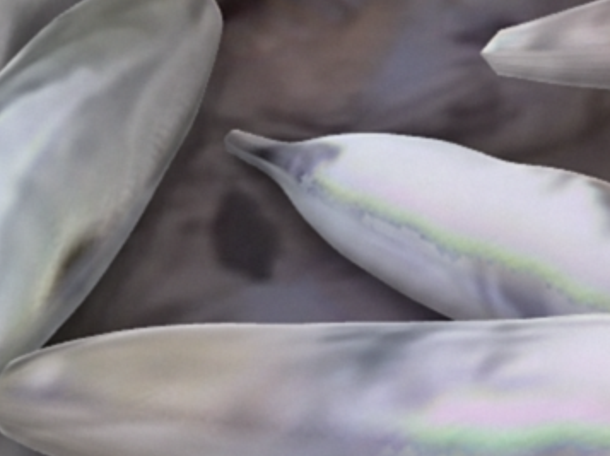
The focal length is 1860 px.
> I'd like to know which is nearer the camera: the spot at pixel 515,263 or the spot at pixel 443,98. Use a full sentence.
Between the spot at pixel 515,263 and the spot at pixel 443,98, the one closer to the camera is the spot at pixel 515,263.
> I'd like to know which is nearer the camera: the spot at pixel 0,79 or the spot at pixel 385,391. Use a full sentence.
Between the spot at pixel 0,79 and the spot at pixel 385,391, the one closer to the camera is the spot at pixel 385,391.
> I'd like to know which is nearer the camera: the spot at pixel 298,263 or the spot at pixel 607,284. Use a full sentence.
Between the spot at pixel 298,263 and the spot at pixel 607,284, the one closer to the camera is the spot at pixel 607,284.
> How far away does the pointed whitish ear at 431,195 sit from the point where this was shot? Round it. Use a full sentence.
The distance from the camera to the pointed whitish ear at 431,195 is 19 inches.
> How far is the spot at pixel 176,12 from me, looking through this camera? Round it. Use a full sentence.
From the viewpoint of this photo, the spot at pixel 176,12 is 22 inches away.
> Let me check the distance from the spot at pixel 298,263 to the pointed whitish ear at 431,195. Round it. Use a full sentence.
The estimated distance from the pointed whitish ear at 431,195 to the spot at pixel 298,263 is 2 inches.
